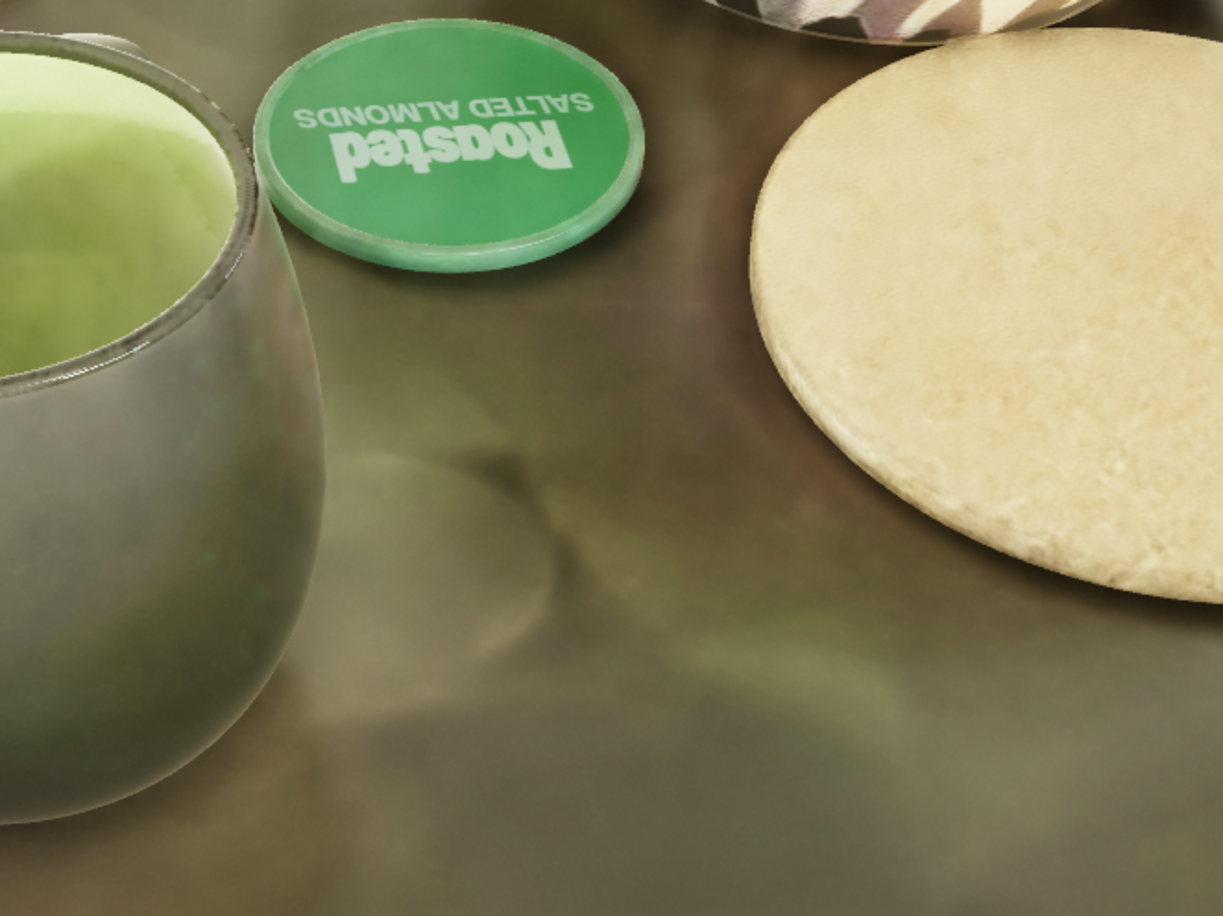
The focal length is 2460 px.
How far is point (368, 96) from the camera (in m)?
0.564
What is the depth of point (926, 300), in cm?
52.0
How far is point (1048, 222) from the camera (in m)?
0.543
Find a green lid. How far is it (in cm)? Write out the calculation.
Pixel: (448, 111)
Opposite edges: (253, 145), (644, 145)
Size in pixels = 644 - 253 = 391 px
Actual size ~ 8.7 cm
Depth = focal length * actual size / size in pixels = 2460 * 8.7 / 391 = 54.7 cm
